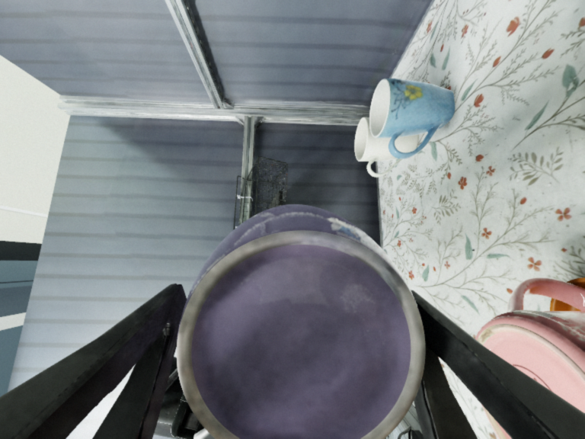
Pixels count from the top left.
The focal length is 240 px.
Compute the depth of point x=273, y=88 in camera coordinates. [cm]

~66.0 cm

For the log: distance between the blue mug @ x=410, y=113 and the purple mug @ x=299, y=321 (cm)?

~36.3 cm

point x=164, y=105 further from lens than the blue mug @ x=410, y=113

Yes

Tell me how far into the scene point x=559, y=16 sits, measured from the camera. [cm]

~21.6 cm

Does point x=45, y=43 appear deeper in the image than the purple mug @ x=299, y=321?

Yes

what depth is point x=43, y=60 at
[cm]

~57.0 cm

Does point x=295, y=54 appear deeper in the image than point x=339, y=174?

No

